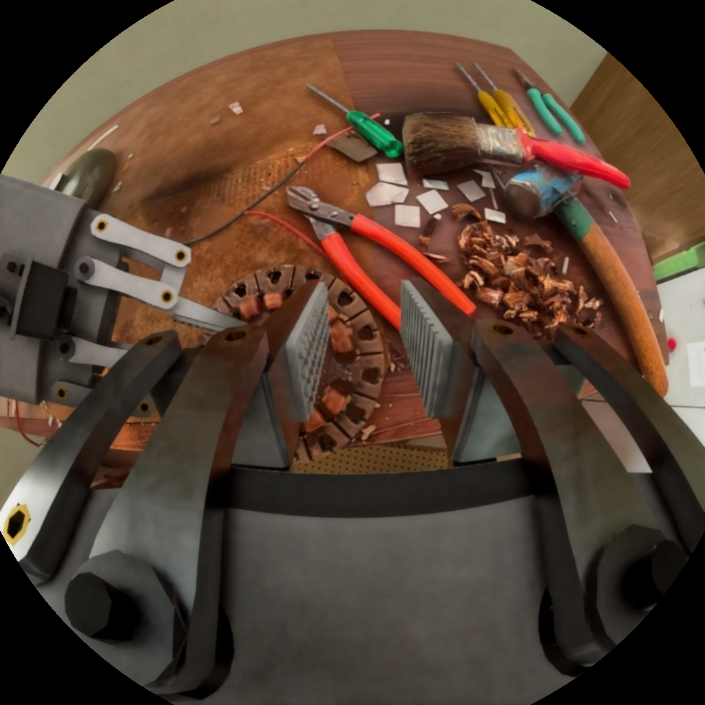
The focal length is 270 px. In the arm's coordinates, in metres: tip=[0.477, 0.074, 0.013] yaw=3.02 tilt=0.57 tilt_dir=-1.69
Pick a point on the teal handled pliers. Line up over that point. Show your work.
Teal handled pliers: at (547, 119)
Going straight down, the gripper lands at: (364, 334)
Offset right in the image: about 0.243 m
Offset up in the image: about 0.273 m
Image right, in the arm's axes = (cos(yaw), sin(yaw)) = (cos(3.02), sin(3.02)) = (-0.993, 0.121)
Image up, in the arm's axes = (-sin(yaw), cos(yaw)) = (-0.121, -0.993)
Move = offset right * image right + offset up * image up = 0.243 * (-0.993, 0.121) + 0.273 * (-0.121, -0.993) = (-0.274, -0.242) m
Target = tip + move = (0.477, 0.074) + (-0.274, -0.242) = (0.203, -0.168) m
Distance to move = sqrt((-0.274)^2 + (-0.242)^2) = 0.366 m
Lined up to begin with (within 0.02 m)? 0.366 >= 0.02, so no
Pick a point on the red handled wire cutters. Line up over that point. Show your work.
Red handled wire cutters: at (306, 203)
Going straight down, the gripper lands at: (364, 334)
Offset right in the image: about -0.040 m
Offset up in the image: about 0.104 m
Image right, in the arm's axes = (cos(yaw), sin(yaw)) = (cos(3.02), sin(3.02)) = (-0.993, 0.121)
Image up, in the arm's axes = (-sin(yaw), cos(yaw)) = (-0.121, -0.993)
Move = offset right * image right + offset up * image up = -0.040 * (-0.993, 0.121) + 0.104 * (-0.121, -0.993) = (0.027, -0.108) m
Target = tip + move = (0.477, 0.074) + (0.027, -0.108) = (0.504, -0.034) m
Distance to move = sqrt(0.027^2 + (-0.108)^2) = 0.111 m
Lined up to begin with (within 0.02 m)? 0.111 >= 0.02, so no
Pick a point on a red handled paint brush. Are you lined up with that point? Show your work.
Red handled paint brush: at (429, 152)
Going straight down, the gripper lands at: (364, 334)
Offset right in the image: about 0.058 m
Offset up in the image: about 0.148 m
Image right, in the arm's axes = (cos(yaw), sin(yaw)) = (cos(3.02), sin(3.02)) = (-0.993, 0.121)
Image up, in the arm's axes = (-sin(yaw), cos(yaw)) = (-0.121, -0.993)
Move = offset right * image right + offset up * image up = 0.058 * (-0.993, 0.121) + 0.148 * (-0.121, -0.993) = (-0.076, -0.140) m
Target = tip + move = (0.477, 0.074) + (-0.076, -0.140) = (0.401, -0.066) m
Distance to move = sqrt((-0.076)^2 + (-0.140)^2) = 0.159 m
Lined up (within 0.02 m)? 0.159 >= 0.02, so no
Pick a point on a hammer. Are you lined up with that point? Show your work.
Hammer: at (537, 193)
Going straight down, the gripper lands at: (364, 334)
Offset right in the image: about 0.138 m
Offset up in the image: about 0.105 m
Image right, in the arm's axes = (cos(yaw), sin(yaw)) = (cos(3.02), sin(3.02)) = (-0.993, 0.121)
Image up, in the arm's axes = (-sin(yaw), cos(yaw)) = (-0.121, -0.993)
Move = offset right * image right + offset up * image up = 0.138 * (-0.993, 0.121) + 0.105 * (-0.121, -0.993) = (-0.150, -0.088) m
Target = tip + move = (0.477, 0.074) + (-0.150, -0.088) = (0.327, -0.014) m
Distance to move = sqrt((-0.150)^2 + (-0.088)^2) = 0.174 m
Lined up (within 0.02 m)? 0.174 >= 0.02, so no
